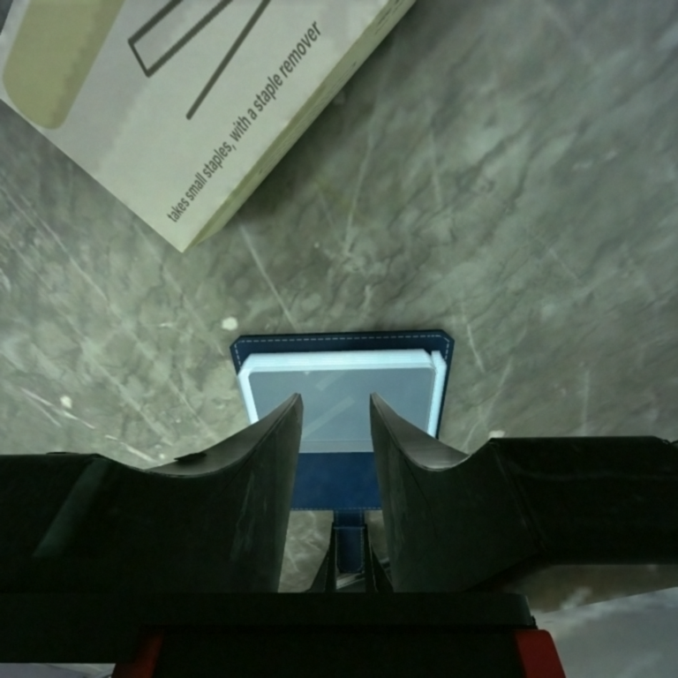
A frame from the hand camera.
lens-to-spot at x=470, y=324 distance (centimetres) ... 14.3
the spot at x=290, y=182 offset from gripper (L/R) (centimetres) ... left by 1.6
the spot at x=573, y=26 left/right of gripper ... right
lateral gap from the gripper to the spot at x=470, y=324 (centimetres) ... right by 6.3
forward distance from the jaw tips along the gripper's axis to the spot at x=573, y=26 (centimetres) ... 4.7
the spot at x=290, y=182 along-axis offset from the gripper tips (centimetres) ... 3.8
